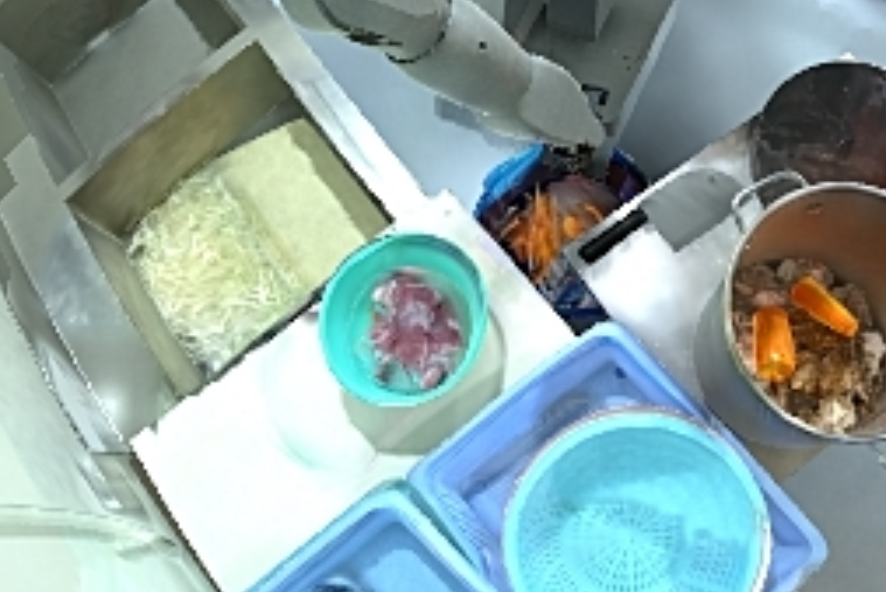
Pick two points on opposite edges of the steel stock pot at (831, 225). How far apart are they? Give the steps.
Actual size ≈ 33.0 cm
Opposite edges: (808, 447), (873, 185)
Apparent size = √((873 - 808)² + (447 - 185)²) = 270 px
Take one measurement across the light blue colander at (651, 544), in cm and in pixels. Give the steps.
Actual size ≈ 31.9 cm
Opposite edges: (505, 544), (770, 544)
Apparent size = 770 - 505 = 265 px
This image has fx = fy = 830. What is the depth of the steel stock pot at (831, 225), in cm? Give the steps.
Depth = focal length × actual size / apparent size = 830 × 33.0 / 270 = 101.4 cm
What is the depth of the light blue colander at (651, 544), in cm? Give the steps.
Depth = focal length × actual size / apparent size = 830 × 31.9 / 265 = 99.9 cm
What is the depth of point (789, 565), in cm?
99.6
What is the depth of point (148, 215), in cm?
142.8
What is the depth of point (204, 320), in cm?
138.4
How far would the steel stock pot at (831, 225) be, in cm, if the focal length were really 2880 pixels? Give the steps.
Depth = focal length × actual size / apparent size = 2880 × 33.0 / 270 = 352.0 cm
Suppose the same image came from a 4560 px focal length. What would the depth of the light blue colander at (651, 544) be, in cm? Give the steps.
Depth = focal length × actual size / apparent size = 4560 × 31.9 / 265 = 548.9 cm
